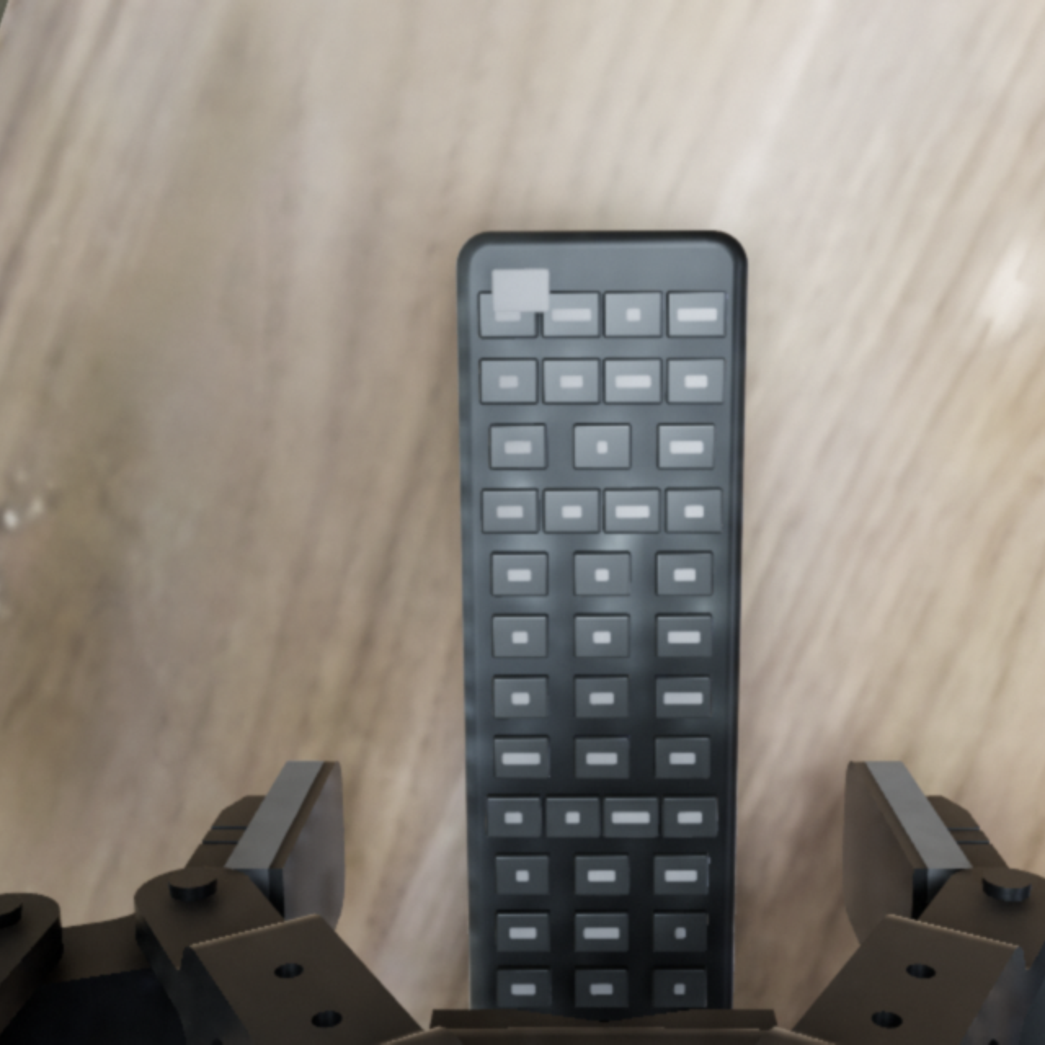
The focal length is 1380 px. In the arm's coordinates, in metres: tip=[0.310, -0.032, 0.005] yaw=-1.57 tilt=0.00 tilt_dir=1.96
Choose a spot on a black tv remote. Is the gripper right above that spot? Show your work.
Black tv remote: pixel (559, 446)
Where the gripper would land: (592, 785)
Gap right in the image ~ -0.005 m
Gap up in the image ~ 0.051 m
Image right, in the arm's axes = (cos(yaw), sin(yaw)) = (cos(-1.57), sin(-1.57)) = (0.001, -1.000)
Image up, in the arm's axes = (-sin(yaw), cos(yaw)) = (1.000, 0.001)
Move = gap right * image right + gap up * image up = -0.005 * (0.001, -1.000) + 0.051 * (1.000, 0.001) = (0.051, 0.005) m
Goal = tip + move = (0.310, -0.032) + (0.051, 0.005) = (0.361, -0.027) m
Length of the move = sqrt(0.051**2 + 0.005**2) = 0.051 m
Lined up (within 0.02 m)? 0.051 >= 0.02, so no
